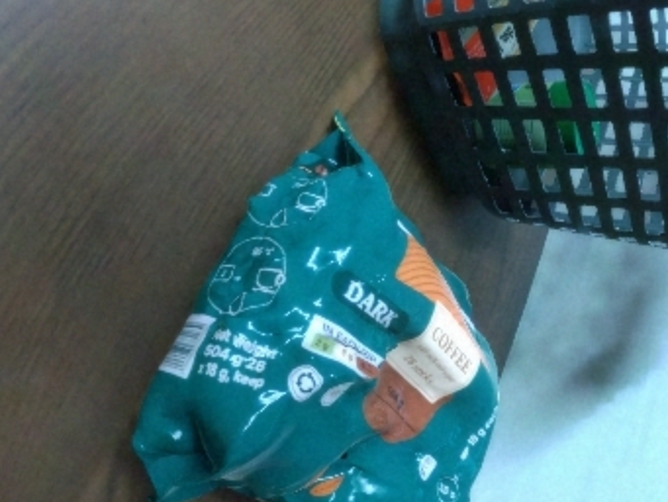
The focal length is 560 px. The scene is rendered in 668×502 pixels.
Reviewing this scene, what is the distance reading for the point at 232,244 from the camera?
257 millimetres

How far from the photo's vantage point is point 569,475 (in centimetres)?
44.4

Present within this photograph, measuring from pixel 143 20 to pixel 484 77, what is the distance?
235 millimetres

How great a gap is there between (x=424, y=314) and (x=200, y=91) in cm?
15.0

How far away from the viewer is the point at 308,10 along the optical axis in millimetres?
301

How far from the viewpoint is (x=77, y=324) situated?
8.73 inches

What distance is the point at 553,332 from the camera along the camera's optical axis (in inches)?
21.13

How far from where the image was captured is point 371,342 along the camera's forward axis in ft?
0.805

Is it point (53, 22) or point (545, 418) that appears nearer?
point (53, 22)

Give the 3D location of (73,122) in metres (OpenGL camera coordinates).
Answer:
(-0.109, 0.048, -0.211)

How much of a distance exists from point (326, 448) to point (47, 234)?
0.495 ft

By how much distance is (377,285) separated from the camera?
0.247m

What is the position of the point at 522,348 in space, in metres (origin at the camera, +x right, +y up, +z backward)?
(0.189, -0.104, -0.546)

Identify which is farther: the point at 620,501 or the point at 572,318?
the point at 572,318

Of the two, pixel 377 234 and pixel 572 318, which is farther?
pixel 572 318

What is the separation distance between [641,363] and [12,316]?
19.56 inches

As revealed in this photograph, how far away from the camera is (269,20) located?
281mm
